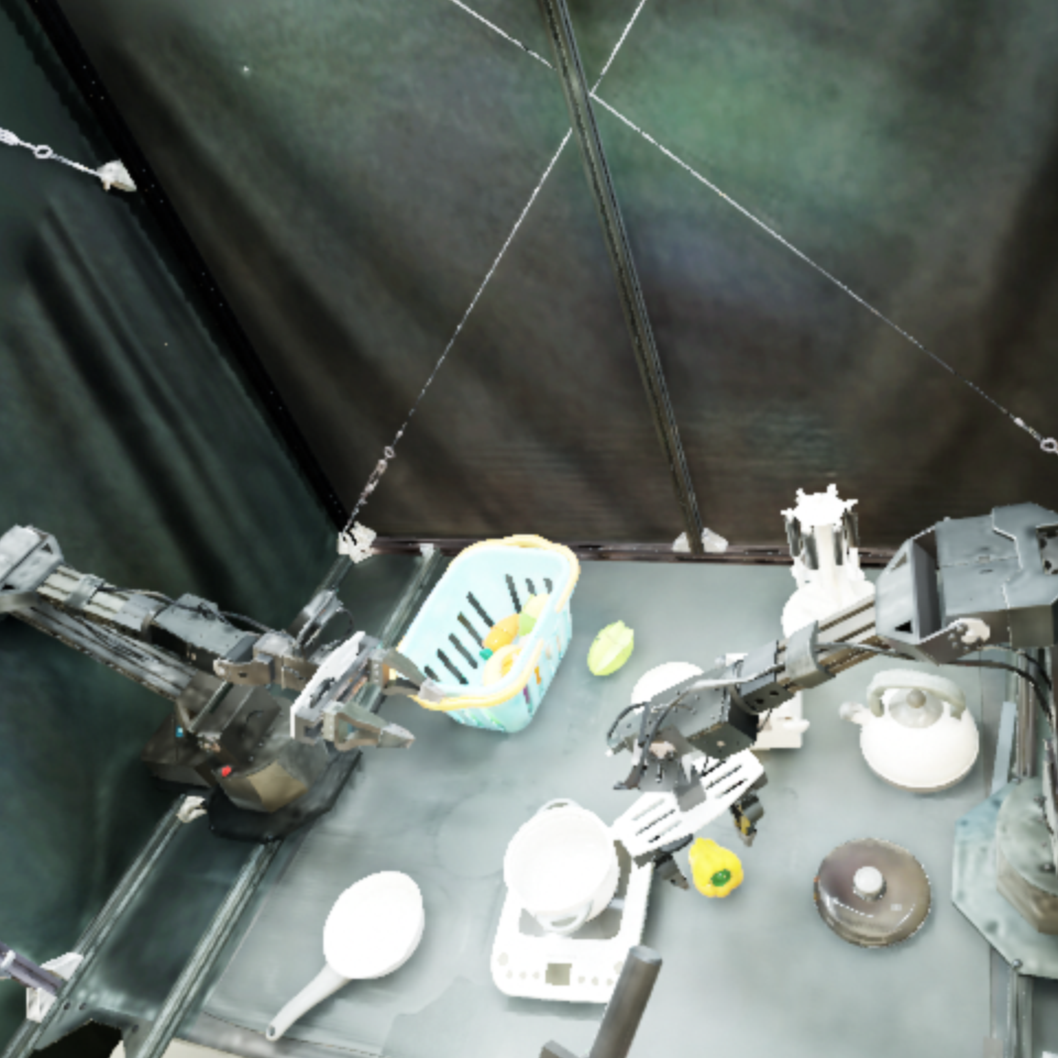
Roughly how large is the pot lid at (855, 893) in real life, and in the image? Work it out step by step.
Physical span ≈ 11.4 cm
Edges: (813, 893), (932, 893)
Span in the image = 932 − 813 = 119 px
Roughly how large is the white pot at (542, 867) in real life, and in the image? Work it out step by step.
Physical span ≈ 11.5 cm
Edges: (523, 907), (604, 826)
Span in the image = √((604 − 523)² + (907 − 826)²) = 115 px
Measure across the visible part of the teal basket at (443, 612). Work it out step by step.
Physical span ≈ 19.2 cm
Edges: (429, 594), (560, 659)
Span in the image = √((560 − 429)² + (659 − 594)²) = 146 px
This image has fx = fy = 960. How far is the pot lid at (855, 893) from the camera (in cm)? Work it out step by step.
Distance from the camera = focal length × physical span ÷ span in the image = 960 × 11.4 ÷ 119 = 92.0 cm
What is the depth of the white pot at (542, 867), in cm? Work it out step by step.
Distance from the camera = focal length × physical span ÷ span in the image = 960 × 11.5 ÷ 115 = 96.0 cm
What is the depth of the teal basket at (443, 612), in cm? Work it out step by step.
Distance from the camera = focal length × physical span ÷ span in the image = 960 × 19.2 ÷ 146 = 126.2 cm
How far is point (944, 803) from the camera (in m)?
1.015
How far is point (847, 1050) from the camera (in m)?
0.868
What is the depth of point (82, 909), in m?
1.149
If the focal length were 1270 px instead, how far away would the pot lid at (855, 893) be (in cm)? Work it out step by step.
Distance from the camera = focal length × physical span ÷ span in the image = 1270 × 11.4 ÷ 119 = 121.7 cm
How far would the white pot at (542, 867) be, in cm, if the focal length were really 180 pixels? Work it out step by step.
Distance from the camera = focal length × physical span ÷ span in the image = 180 × 11.5 ÷ 115 = 18.0 cm
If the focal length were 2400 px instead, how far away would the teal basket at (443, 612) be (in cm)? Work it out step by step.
Distance from the camera = focal length × physical span ÷ span in the image = 2400 × 19.2 ÷ 146 = 315.6 cm
